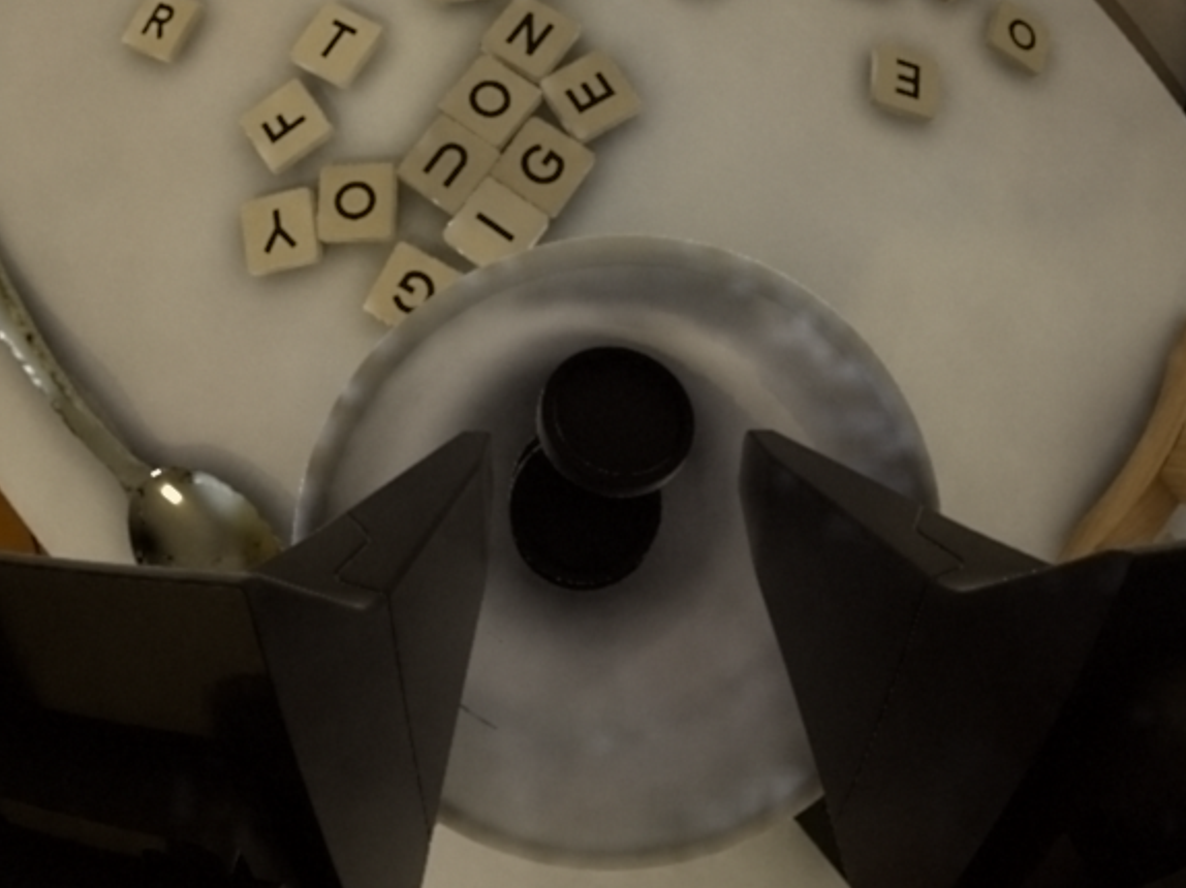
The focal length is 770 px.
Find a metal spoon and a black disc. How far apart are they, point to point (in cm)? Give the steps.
Metal spoon: at (195, 525), depth ≈ 18.7 cm
Black disc: at (635, 438), depth ≈ 15.6 cm
Offset in the image plane ≈ 11.2 cm
Depth offset = 18.7 - 15.6 = 3.1 cm
Distance = √(offset in the image plane² + depth offset²) = √(11.2² + 3.1²) = 11.6 cm
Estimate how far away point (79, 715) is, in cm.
4.3
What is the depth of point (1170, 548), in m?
0.04
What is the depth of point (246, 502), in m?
0.18
